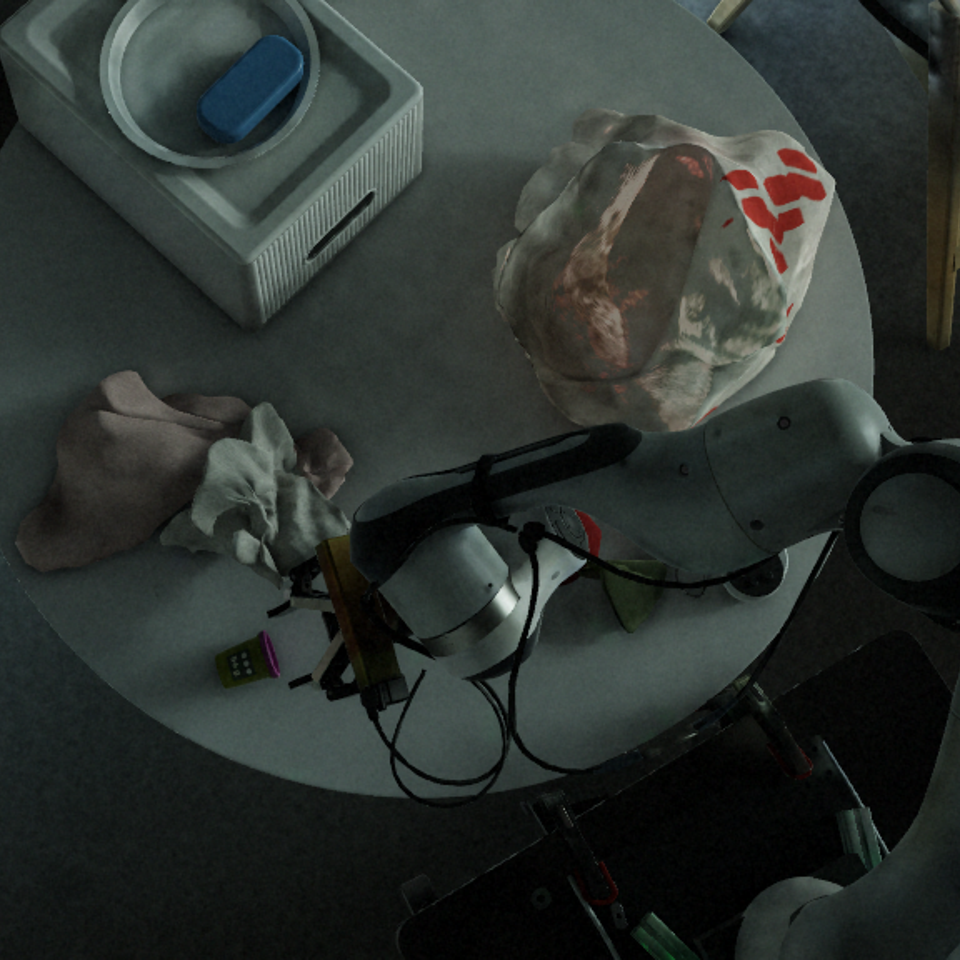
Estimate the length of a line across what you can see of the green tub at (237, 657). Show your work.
Real size: about 4.8 cm
Edges: (217, 671), (262, 657)
Size in pixels = sqrt((262 - 217)^2 + (671 - 657)^2) = 47 px
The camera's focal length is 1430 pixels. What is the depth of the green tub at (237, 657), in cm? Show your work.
Depth = focal length * real size / size in pixels = 1430 * 4.8 / 47 = 146.0 cm
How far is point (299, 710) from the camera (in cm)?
145.8
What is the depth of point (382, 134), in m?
1.45
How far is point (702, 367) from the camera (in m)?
1.47
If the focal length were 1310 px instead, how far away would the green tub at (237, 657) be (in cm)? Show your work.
Depth = focal length * real size / size in pixels = 1310 * 4.8 / 47 = 133.8 cm
